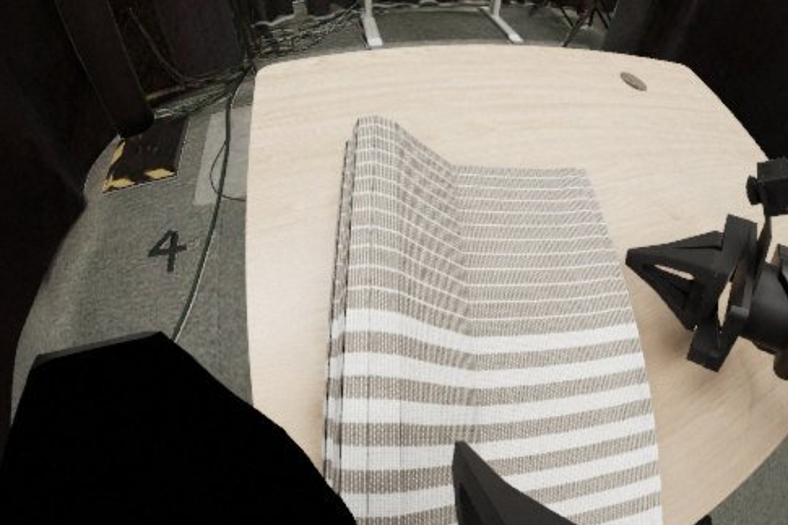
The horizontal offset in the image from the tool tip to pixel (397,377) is 0.014 m right.
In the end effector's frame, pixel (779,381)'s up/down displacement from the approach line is 0.091 m down.
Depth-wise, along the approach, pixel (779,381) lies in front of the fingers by 0.077 m.
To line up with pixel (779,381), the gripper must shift right.
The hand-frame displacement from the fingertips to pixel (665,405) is 0.227 m right, 0.078 m down and 0.087 m forward.
